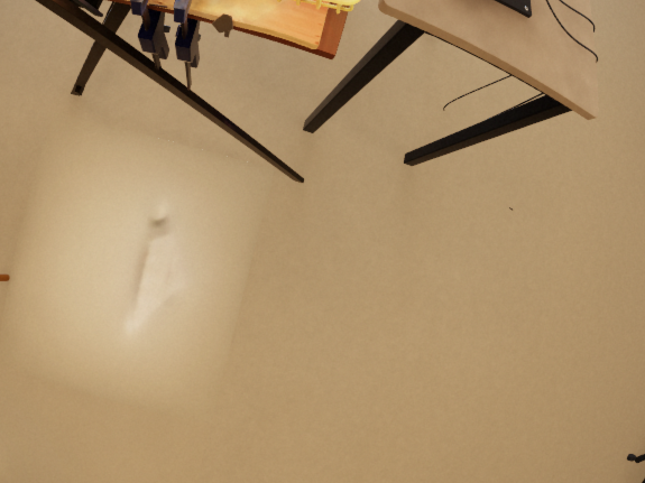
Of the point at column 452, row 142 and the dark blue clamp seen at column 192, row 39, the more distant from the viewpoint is the point at column 452, row 142.
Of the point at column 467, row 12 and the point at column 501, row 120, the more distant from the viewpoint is the point at column 501, row 120.
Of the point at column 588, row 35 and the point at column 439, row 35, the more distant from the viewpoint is the point at column 588, row 35.
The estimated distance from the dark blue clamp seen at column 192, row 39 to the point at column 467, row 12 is 16 in.
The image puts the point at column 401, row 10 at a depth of 21 in.
